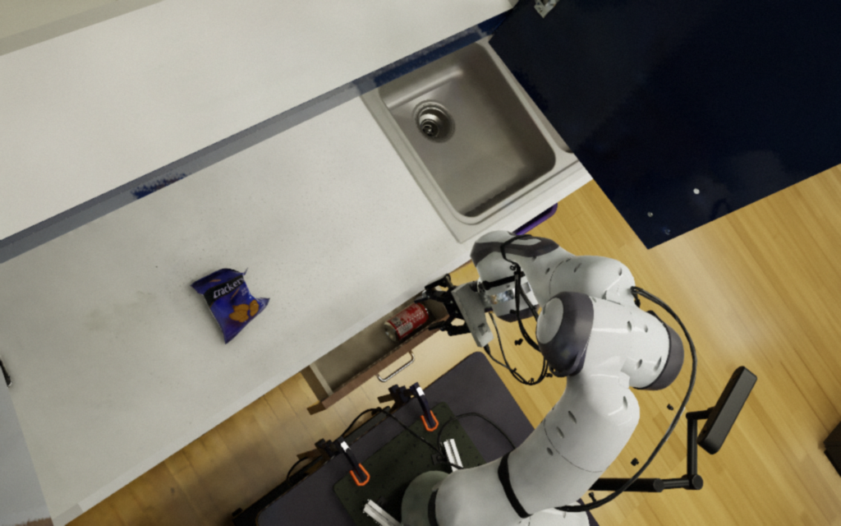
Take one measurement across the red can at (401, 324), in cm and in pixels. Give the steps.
Physical span ≈ 11.4 cm
Endpoints: (387, 334), (426, 308)
Span in pixels = √((426 − 387)² + (334 − 308)²) = 47 px
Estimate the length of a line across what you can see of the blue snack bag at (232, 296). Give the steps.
Physical span ≈ 12.4 cm
Endpoints: (217, 270), (248, 322)
Span in pixels = √((248 − 217)² + (322 − 270)²) = 61 px
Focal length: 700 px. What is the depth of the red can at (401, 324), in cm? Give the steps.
Distance from the camera = focal length × physical span / span in pixels = 700 × 11.4 / 47 = 169.8 cm
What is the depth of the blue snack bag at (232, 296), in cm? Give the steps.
Distance from the camera = focal length × physical span / span in pixels = 700 × 12.4 / 61 = 142.3 cm
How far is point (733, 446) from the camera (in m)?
2.857
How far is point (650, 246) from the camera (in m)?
1.131
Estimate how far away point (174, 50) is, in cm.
85.8
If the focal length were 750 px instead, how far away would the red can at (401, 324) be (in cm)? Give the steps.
Distance from the camera = focal length × physical span / span in pixels = 750 × 11.4 / 47 = 181.9 cm
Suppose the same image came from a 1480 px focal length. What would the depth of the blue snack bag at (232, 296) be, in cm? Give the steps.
Distance from the camera = focal length × physical span / span in pixels = 1480 × 12.4 / 61 = 300.9 cm
